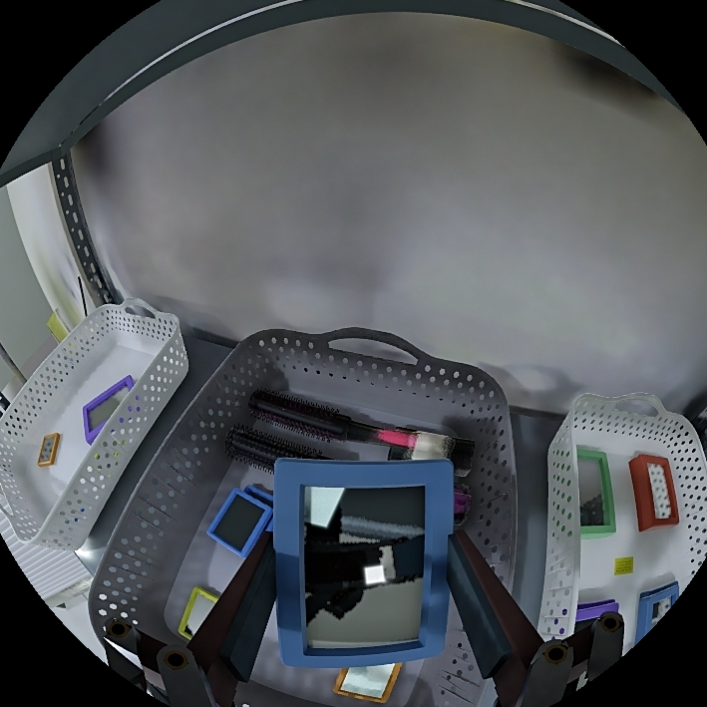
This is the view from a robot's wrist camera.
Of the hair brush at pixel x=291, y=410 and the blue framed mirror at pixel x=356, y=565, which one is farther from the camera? hair brush
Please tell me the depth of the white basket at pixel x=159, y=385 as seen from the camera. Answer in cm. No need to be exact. 26
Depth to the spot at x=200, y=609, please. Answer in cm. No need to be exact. 13
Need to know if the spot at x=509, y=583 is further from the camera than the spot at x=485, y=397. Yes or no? no
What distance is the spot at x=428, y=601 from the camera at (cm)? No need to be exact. 8
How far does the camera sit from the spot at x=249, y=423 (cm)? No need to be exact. 28
